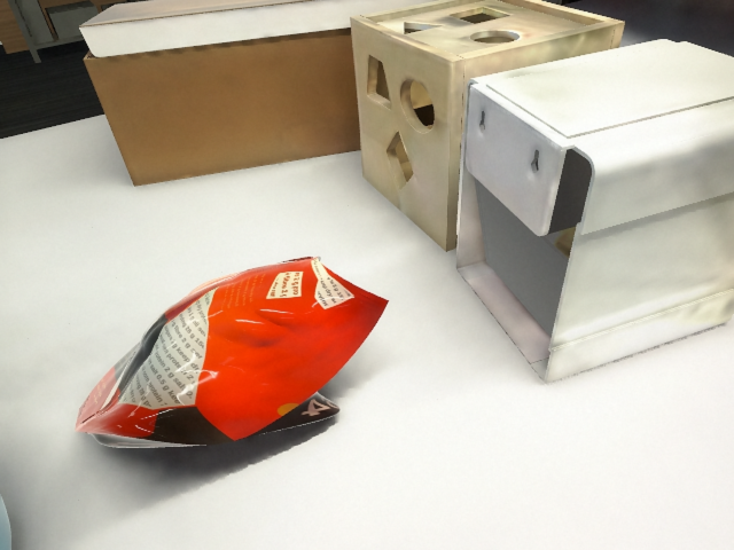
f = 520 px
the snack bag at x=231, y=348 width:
8.2 cm.
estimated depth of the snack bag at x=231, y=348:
23.8 cm.
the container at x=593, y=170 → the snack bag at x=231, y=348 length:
17.3 cm.
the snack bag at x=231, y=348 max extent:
16.1 cm.
